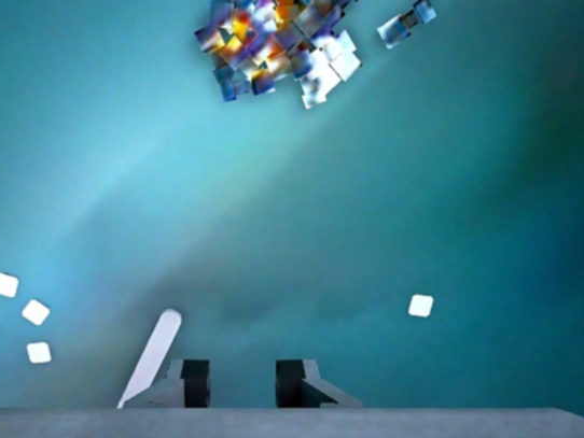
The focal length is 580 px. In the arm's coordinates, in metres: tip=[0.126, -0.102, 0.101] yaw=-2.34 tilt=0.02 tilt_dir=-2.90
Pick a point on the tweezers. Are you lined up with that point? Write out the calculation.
Tweezers: at (165, 321)
Going straight down, the gripper lands at: (241, 332)
Error right in the picture ≈ -0.032 m
Error up in the picture ≈ 0.008 m
Picture right, in the arm's axes = (cos(yaw), sin(yaw)) = (cos(-2.34), sin(-2.34)) = (-0.696, -0.718)
Picture up, in the arm's axes = (-sin(yaw), cos(yaw)) = (0.718, -0.696)
Move = error right * picture right + error up * picture up = -0.032 * (-0.696, -0.718) + 0.008 * (0.718, -0.696) = (0.028, 0.017) m
Target = tip + move = (0.126, -0.102) + (0.028, 0.017) = (0.154, -0.085) m
Length of the move = sqrt(0.028^2 + 0.017^2) = 0.033 m
Lined up (within 0.02 m)? 0.033 >= 0.02, so no
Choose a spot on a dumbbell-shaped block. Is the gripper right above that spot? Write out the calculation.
Dumbbell-shaped block: at (401, 25)
Going straight down, the gripper lands at: (241, 332)
Error right in the picture ≈ 0.058 m
Error up in the picture ≈ 0.126 m
Picture right, in the arm's axes = (cos(yaw), sin(yaw)) = (cos(-2.34), sin(-2.34)) = (-0.696, -0.718)
Picture up, in the arm's axes = (-sin(yaw), cos(yaw)) = (0.718, -0.696)
Move = error right * picture right + error up * picture up = 0.058 * (-0.696, -0.718) + 0.126 * (0.718, -0.696) = (0.050, -0.129) m
Target = tip + move = (0.126, -0.102) + (0.050, -0.129) = (0.176, -0.231) m
Length of the move = sqrt(0.050^2 + (-0.129)^2) = 0.138 m
Lined up (within 0.02 m)? 0.138 >= 0.02, so no
